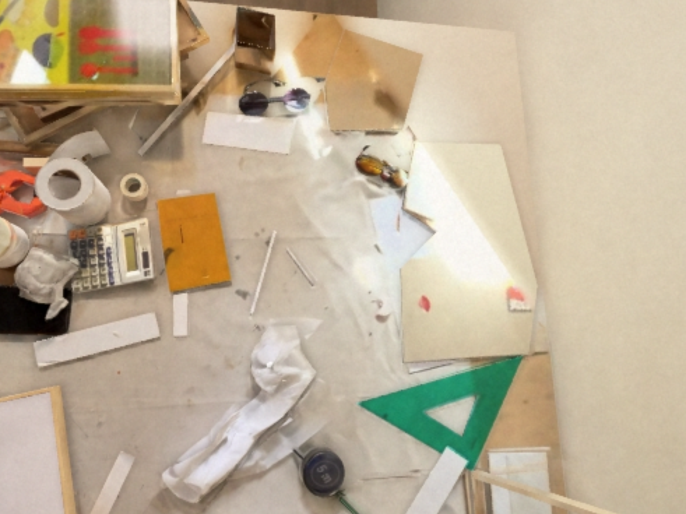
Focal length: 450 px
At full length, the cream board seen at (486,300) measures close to 16 in.
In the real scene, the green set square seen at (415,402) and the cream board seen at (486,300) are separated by 9 in, point to point.
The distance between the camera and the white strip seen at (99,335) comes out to 29 in.
